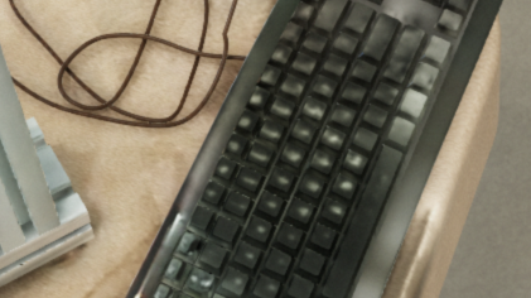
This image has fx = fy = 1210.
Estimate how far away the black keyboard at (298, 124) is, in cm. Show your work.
Actual size ≈ 14.4 cm
Endpoints: (227, 95), (428, 179)
Apparent size = √((428 - 227)² + (179 - 95)²) = 218 px
Distance = focal length × actual size / apparent size = 1210 × 14.4 / 218 = 79.9 cm
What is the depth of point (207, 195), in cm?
76.7
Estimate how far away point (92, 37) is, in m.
0.870
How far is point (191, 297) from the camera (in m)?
0.741
